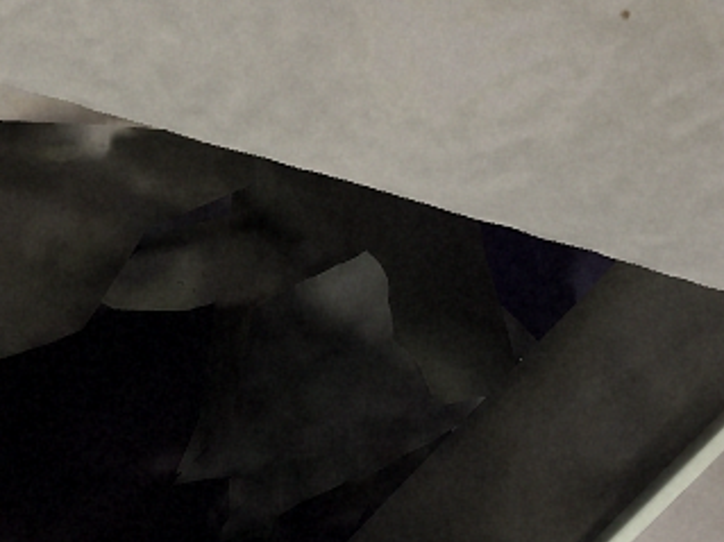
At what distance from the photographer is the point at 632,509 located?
1.141ft

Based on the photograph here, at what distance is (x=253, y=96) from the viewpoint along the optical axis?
314mm

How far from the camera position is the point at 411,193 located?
1.054ft

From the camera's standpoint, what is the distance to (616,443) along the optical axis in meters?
0.370

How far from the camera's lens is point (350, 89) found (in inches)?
12.38

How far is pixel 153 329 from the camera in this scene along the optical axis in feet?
2.122

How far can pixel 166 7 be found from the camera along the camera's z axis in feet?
1.013

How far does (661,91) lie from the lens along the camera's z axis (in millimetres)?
317
